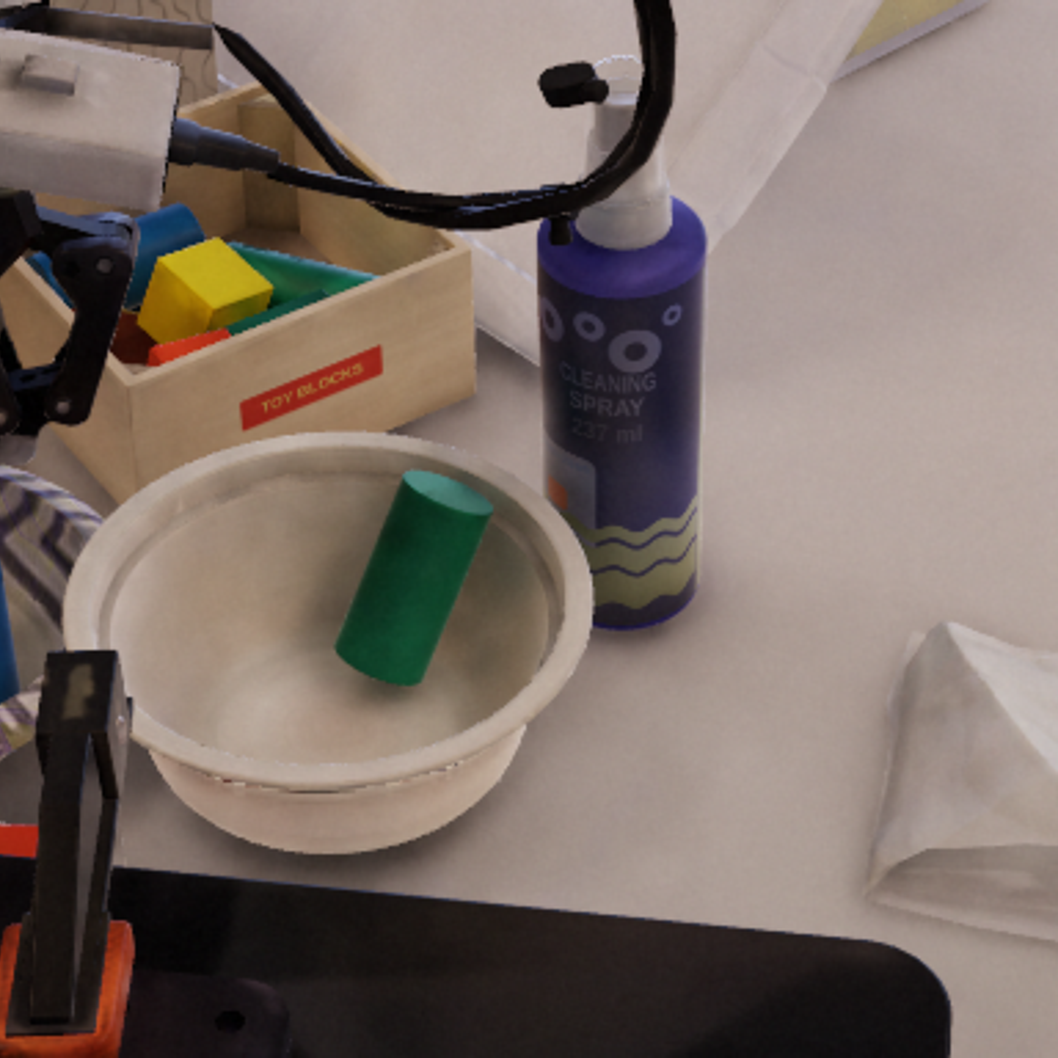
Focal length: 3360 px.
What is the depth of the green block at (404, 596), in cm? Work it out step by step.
Actual size ≈ 6.5 cm
Edges: (372, 677), (453, 479)
Apparent size = √((453 − 372)² + (677 − 479)²) = 214 px
Distance = focal length × actual size / apparent size = 3360 × 6.5 / 214 = 102.1 cm
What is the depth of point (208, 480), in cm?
102.8
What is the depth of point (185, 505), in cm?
102.7
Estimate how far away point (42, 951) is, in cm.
72.1
